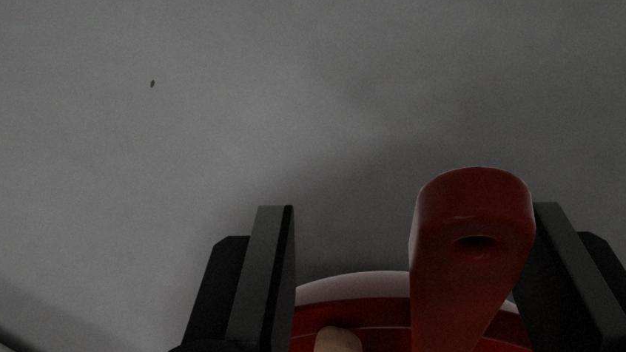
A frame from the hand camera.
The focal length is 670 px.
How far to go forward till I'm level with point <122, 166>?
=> Only counting the approach direction, point <122, 166> is forward of the fingertip plane by 5.9 centimetres.
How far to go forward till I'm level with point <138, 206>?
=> Only counting the approach direction, point <138, 206> is forward of the fingertip plane by 5.9 centimetres.
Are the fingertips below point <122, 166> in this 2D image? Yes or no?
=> Yes.
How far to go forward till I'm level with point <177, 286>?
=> Only counting the approach direction, point <177, 286> is forward of the fingertip plane by 5.9 centimetres.
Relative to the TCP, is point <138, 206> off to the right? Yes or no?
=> No.
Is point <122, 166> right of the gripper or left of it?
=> The lateral correction needed for point <122, 166> is to the left.
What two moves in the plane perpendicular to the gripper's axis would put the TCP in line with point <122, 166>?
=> To line the gripper up with point <122, 166> in its own frame, it should move 7.2 centimetres left and 1.7 centimetres down.
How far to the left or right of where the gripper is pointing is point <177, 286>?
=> Measured sideways from the fingers, the position of point <177, 286> is 6.1 centimetres left.
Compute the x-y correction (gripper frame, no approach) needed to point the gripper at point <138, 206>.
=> The in-plane displacement from the gripper axis to point <138, 206> amounts to 6.9 centimetres left and 2.9 centimetres down.
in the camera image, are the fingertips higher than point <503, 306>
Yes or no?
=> Yes.
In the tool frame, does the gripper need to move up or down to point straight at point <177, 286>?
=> In the gripper frame, pointing straight at point <177, 286> requires the gripper to move down.
